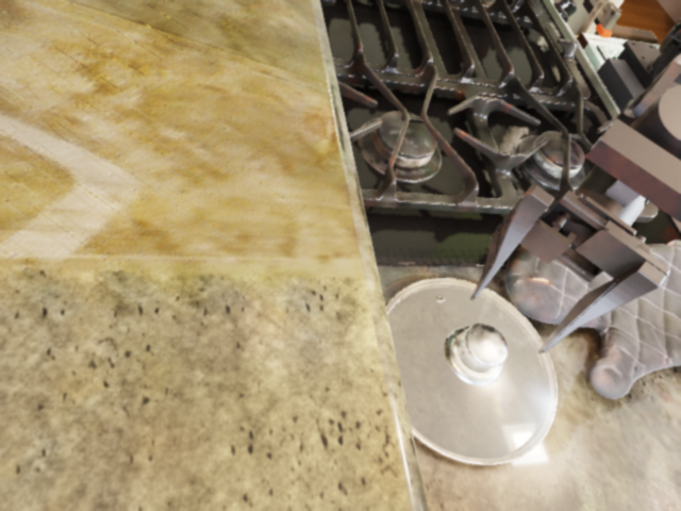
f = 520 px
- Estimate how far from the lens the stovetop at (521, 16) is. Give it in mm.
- 893 millimeters
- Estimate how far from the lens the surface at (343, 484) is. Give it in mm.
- 269 millimeters
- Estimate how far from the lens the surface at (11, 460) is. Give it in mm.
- 240 millimeters
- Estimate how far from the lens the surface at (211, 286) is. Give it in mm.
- 313 millimeters
